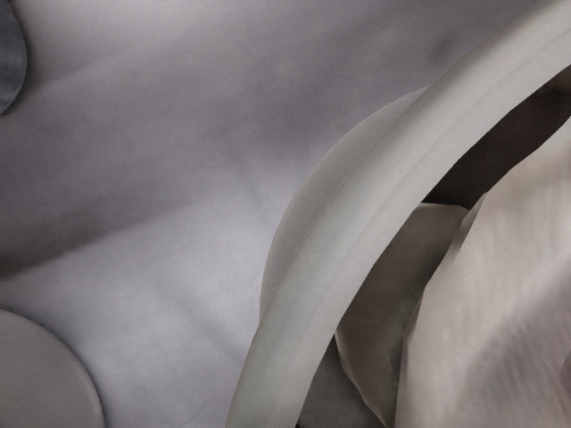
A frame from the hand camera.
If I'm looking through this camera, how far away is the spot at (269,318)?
approximately 78 millimeters
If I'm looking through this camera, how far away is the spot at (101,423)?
approximately 397 millimeters
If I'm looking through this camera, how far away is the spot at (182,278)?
approximately 391 millimeters
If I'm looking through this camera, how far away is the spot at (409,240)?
approximately 171 millimeters
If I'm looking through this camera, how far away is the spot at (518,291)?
approximately 128 millimeters
